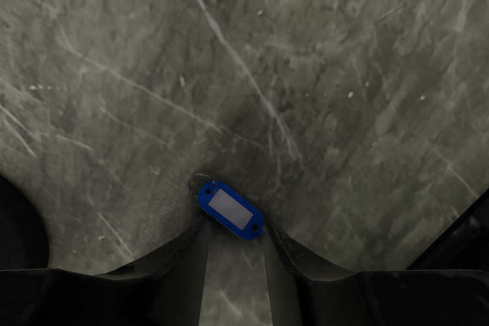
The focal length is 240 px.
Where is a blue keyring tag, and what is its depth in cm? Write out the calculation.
Position in the image: (232, 208)
Opposite edges: (221, 223), (241, 196)
Span in pixels = √((241 - 221)² + (223 - 196)²) = 34 px
Actual span ≈ 2.1 cm
Depth = focal length × actual span / span in pixels = 240 × 2.1 / 34 = 14.8 cm
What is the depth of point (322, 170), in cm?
15.6
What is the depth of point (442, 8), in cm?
13.4
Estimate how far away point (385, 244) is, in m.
0.17
